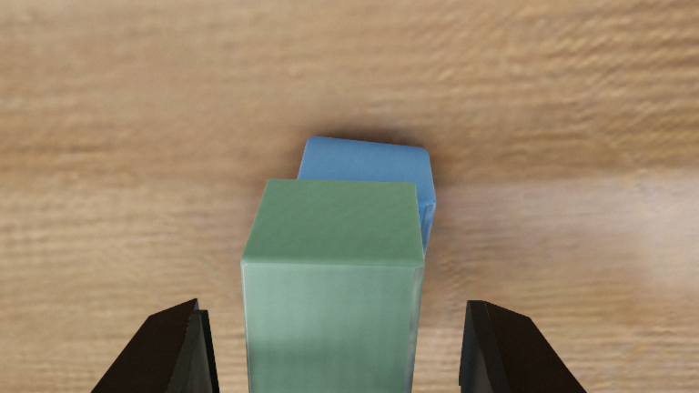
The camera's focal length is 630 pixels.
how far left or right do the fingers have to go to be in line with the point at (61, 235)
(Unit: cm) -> It comes to 7.5 centimetres to the left.
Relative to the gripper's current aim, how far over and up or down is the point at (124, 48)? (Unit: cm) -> Shift it 5.0 centimetres to the left and 4.9 centimetres up.
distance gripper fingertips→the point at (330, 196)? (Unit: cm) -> I'd put it at 3.2 centimetres.
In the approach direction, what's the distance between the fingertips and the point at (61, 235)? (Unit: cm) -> The point at (61, 235): 4.6 centimetres.
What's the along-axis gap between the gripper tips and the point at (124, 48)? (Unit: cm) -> Close to 4.7 centimetres.
